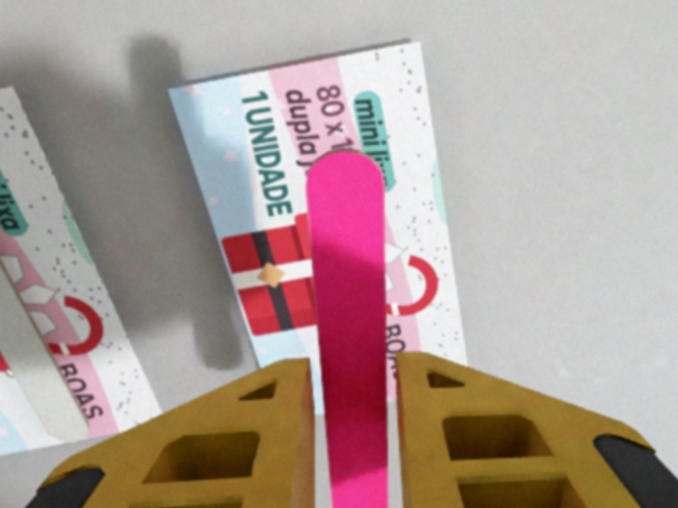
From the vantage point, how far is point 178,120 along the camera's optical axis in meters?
0.12

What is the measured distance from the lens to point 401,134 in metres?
0.12

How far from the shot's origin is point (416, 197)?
12.9cm

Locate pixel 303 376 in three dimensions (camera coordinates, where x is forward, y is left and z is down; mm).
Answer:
(86, 5, 16)

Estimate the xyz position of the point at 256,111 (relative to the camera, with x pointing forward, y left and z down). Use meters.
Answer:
(0.118, 0.016, -0.029)

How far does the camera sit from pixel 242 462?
0.252 ft

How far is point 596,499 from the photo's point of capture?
2.24 inches

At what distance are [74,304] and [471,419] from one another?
10.2cm

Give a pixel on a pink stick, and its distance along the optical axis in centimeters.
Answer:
(334, 214), 7.8 centimeters

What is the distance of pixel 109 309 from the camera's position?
143 mm

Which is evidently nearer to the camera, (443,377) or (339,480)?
(443,377)

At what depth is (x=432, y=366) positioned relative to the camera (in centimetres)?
8.6

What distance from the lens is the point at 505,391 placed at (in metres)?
0.08

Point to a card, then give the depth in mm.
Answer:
(89, 324), 146 mm

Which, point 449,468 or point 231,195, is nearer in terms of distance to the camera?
point 449,468

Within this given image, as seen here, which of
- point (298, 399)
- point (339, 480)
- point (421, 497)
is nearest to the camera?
point (421, 497)

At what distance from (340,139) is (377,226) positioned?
0.05m

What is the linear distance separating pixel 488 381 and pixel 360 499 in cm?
4.5
